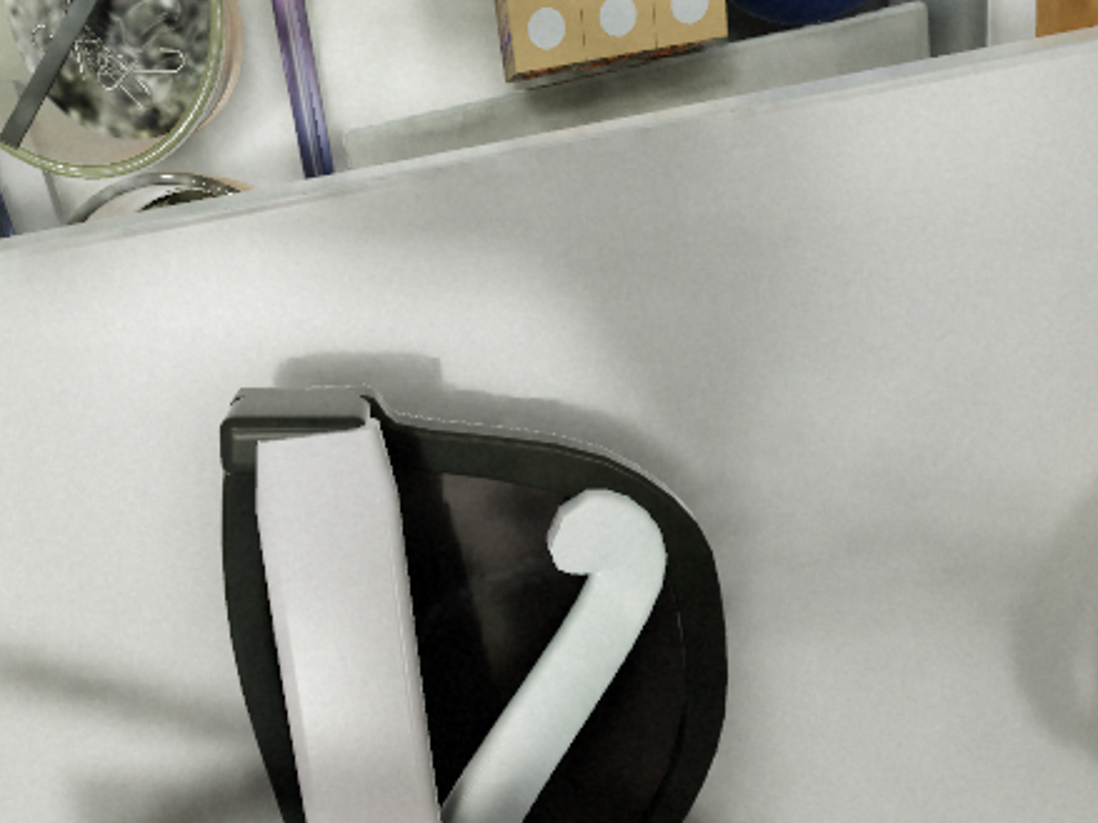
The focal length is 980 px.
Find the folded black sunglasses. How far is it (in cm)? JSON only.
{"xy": [443, 644], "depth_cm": 9.7}
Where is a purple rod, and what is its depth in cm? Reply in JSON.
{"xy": [303, 98], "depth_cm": 30.0}
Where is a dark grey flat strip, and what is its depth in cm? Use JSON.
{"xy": [16, 133], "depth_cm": 25.8}
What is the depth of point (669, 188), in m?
0.087
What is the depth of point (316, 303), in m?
0.090
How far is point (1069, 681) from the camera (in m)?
0.107
